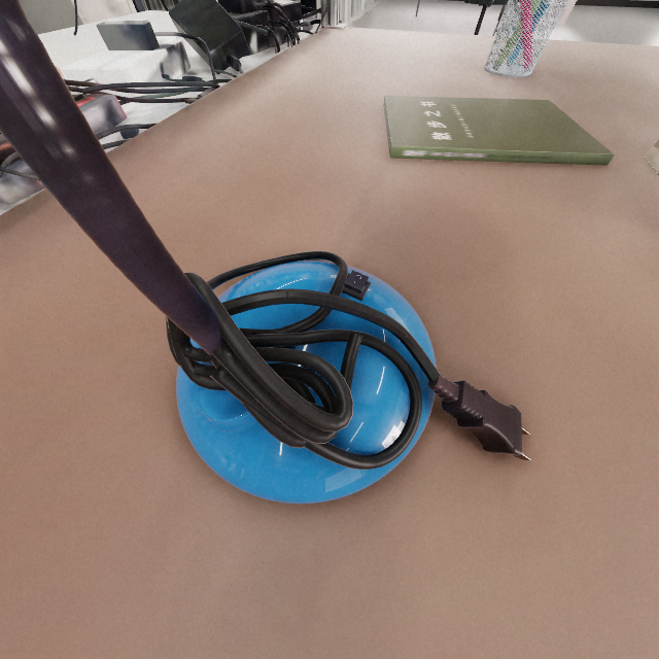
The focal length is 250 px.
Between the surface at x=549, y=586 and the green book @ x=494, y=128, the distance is 42.1 centimeters.
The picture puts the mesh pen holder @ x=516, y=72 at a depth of 44.1 centimeters.
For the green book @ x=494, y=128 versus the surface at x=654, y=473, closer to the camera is the surface at x=654, y=473.
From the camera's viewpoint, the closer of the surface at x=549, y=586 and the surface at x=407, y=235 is the surface at x=549, y=586.
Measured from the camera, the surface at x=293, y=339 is 10.4 centimeters away.
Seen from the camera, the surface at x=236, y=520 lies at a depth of 10.7 centimeters.
